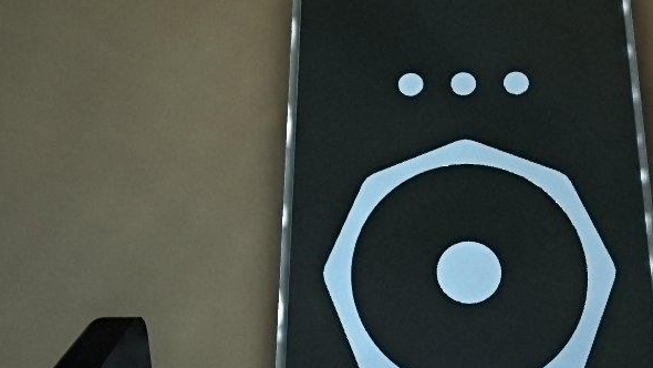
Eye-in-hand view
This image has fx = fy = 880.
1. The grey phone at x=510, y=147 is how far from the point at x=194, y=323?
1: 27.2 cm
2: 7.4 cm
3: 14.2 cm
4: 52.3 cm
2: 7.4 cm
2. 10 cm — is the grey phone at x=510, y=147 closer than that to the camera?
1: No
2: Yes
1: No
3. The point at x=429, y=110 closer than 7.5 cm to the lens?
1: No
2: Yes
1: No
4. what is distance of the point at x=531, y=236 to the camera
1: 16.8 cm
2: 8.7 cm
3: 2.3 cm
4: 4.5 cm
1: 16.8 cm
